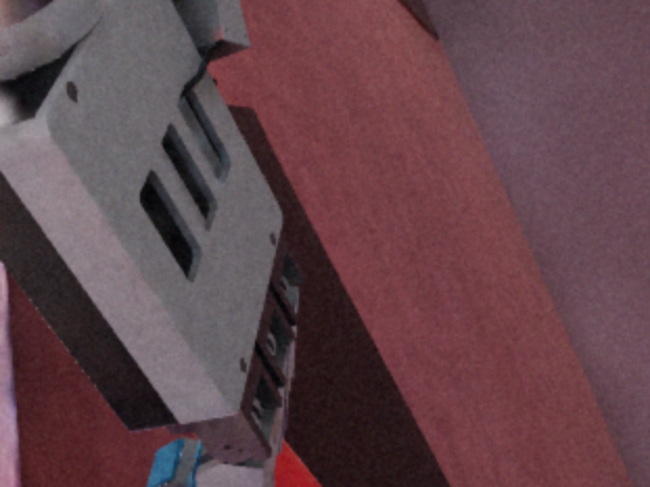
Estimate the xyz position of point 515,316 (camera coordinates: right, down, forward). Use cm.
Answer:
(27.4, 10.6, 146.8)

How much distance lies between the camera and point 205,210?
1.112 ft

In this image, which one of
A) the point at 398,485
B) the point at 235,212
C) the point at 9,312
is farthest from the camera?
the point at 398,485

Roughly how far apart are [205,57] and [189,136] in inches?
1.27

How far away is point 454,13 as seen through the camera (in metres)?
2.110

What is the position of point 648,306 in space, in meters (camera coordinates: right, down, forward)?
(0.519, 0.101, 1.650)

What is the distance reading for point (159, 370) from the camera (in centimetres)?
29.0

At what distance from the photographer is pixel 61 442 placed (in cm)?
51.8

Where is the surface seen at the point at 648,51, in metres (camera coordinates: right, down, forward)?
(0.573, -0.341, 1.825)

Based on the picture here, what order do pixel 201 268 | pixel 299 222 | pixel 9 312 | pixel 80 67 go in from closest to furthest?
pixel 80 67 → pixel 201 268 → pixel 9 312 → pixel 299 222

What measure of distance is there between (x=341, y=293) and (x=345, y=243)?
0.141 meters

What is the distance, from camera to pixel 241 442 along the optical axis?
1.040ft

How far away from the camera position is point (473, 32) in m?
2.063

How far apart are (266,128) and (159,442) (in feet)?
1.560

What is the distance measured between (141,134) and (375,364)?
0.619 m

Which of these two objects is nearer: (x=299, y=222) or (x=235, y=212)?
(x=235, y=212)

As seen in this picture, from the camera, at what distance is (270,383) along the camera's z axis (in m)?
0.334

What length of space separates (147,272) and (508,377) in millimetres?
1066

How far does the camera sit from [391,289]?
107.8 centimetres

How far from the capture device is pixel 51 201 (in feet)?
0.830

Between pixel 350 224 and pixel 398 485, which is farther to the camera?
pixel 350 224

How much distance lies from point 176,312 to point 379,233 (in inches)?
34.06

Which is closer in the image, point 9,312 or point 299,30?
point 9,312
